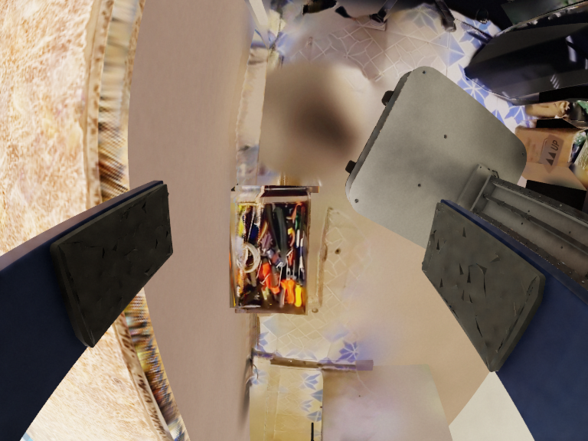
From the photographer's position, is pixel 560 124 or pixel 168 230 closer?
pixel 168 230

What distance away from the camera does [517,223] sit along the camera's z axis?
0.603m

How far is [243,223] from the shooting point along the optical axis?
0.776 metres

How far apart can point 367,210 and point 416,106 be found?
350mm

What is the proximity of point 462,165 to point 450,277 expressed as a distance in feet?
2.903

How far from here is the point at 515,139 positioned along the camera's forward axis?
73.5cm

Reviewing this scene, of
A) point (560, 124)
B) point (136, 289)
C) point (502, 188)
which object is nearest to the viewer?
point (136, 289)

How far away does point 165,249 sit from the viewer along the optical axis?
86 millimetres

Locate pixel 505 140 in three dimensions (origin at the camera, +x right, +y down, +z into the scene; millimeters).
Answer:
(718, -271, 740)

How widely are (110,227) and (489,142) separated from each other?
3.307ft

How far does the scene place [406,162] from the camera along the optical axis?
0.786 metres

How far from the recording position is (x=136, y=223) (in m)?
0.067

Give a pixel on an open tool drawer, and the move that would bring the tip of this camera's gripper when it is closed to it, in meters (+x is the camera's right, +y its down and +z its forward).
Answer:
(258, 210), offset (-0.101, -0.031, 0.689)

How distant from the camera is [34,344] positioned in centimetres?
3.1

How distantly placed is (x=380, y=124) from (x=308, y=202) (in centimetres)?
36.5

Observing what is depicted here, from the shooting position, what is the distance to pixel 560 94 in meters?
0.819

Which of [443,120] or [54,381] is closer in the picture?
[54,381]

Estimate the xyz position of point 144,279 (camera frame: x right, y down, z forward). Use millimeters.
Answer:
(-43, 17, 72)
